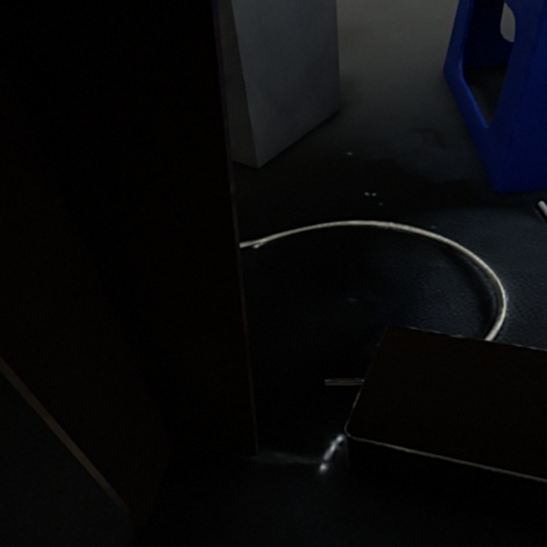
the surface at (343, 462) camera distance - 32.1 cm
the surface at (19, 540) range from camera - 30.4 cm
viewer distance to the surface at (65, 205) - 23.0 cm
